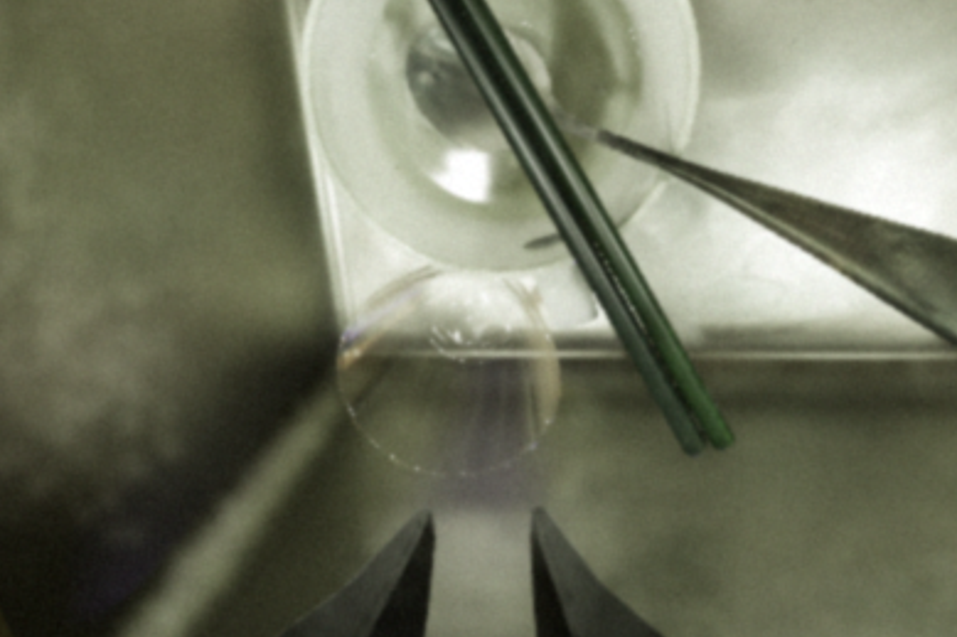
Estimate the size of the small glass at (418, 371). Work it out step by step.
Actual span ≈ 7.5 cm
Edges: (337, 371), (558, 371)
Span in the image = 558 − 337 = 221 px
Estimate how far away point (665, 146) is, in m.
0.16
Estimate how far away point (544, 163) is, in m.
0.15
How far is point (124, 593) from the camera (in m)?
0.15
